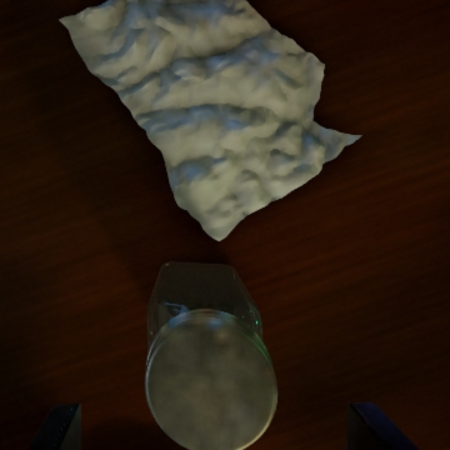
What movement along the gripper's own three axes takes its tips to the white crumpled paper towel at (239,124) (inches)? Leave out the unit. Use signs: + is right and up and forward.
[0.9, 4.1, 3.8]
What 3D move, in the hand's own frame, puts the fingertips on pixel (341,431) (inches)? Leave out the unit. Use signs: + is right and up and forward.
[3.5, -2.9, 4.6]
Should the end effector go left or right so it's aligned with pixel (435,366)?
right
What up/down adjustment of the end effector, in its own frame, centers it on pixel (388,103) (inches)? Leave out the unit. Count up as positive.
4.8
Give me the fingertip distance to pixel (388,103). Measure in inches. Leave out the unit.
8.0
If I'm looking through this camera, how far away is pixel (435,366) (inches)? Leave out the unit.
9.3
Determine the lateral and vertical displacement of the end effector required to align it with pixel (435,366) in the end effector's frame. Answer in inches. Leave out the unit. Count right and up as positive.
[5.7, -1.3]
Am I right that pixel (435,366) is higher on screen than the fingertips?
yes
